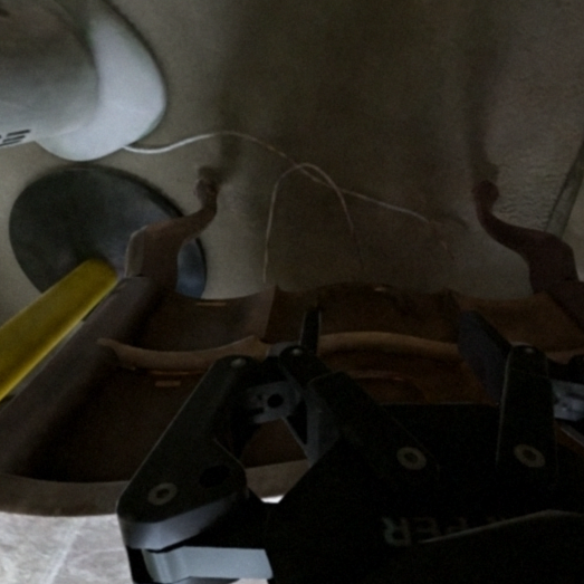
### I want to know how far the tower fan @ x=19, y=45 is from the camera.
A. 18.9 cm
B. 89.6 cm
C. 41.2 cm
C

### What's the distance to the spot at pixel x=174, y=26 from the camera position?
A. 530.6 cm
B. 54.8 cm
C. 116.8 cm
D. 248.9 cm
B

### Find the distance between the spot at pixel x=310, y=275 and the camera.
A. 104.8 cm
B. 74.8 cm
B

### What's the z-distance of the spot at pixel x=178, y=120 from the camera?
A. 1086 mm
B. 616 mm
B

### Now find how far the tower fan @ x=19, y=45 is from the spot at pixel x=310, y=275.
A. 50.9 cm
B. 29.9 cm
A

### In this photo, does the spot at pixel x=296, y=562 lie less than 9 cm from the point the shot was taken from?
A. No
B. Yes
B

